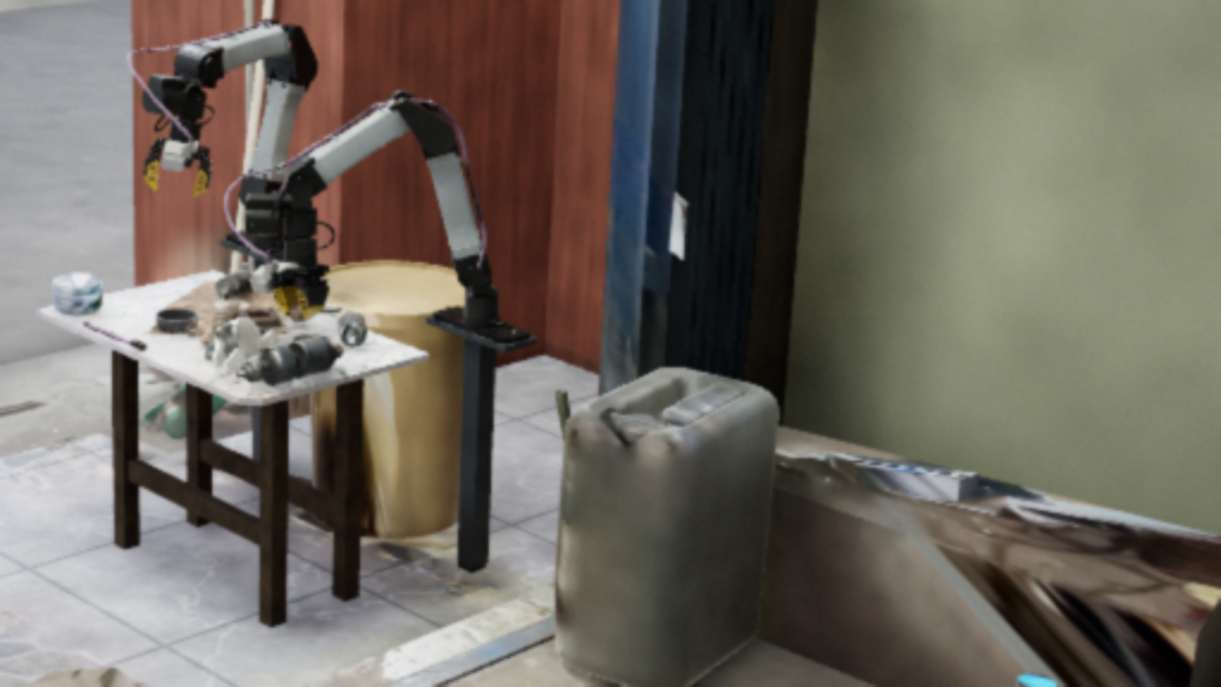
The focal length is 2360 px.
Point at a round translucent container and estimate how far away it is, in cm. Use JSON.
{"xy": [67, 292], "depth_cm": 427.6}
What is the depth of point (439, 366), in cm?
450.2
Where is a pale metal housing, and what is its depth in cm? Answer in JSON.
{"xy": [244, 347], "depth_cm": 405.7}
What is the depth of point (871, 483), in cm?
390.3
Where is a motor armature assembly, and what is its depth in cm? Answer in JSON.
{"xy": [320, 351], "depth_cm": 404.4}
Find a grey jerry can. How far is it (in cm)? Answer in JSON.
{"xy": [635, 547], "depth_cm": 374.0}
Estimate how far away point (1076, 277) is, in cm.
387.2
